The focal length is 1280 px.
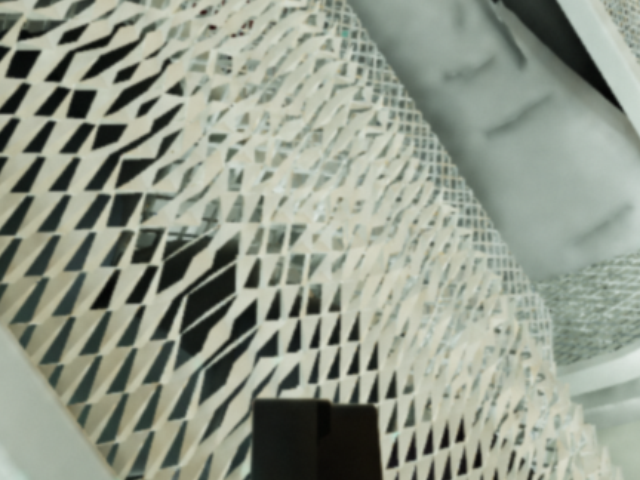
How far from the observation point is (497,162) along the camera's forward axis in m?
0.568

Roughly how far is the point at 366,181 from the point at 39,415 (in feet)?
0.356

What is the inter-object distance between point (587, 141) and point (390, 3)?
0.103 metres

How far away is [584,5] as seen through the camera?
483 mm

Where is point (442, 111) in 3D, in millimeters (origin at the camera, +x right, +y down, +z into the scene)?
(54, -57, 569)

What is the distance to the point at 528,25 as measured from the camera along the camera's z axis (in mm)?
577

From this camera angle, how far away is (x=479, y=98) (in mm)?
558

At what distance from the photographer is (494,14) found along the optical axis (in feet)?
1.857

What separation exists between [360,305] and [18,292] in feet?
0.226

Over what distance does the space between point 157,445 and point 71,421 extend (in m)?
0.028

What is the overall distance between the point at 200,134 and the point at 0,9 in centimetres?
3.4

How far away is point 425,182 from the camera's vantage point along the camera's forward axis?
0.229m

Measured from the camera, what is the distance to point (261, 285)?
0.552 feet

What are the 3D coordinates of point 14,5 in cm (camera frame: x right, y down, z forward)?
(-3.6, -2.8, 14.9)

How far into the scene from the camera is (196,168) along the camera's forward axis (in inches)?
15.35

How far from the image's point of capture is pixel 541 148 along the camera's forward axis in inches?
21.79

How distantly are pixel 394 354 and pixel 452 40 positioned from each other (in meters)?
0.382

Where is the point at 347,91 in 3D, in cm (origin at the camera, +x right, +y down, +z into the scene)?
(0.5, -2.5, 21.8)
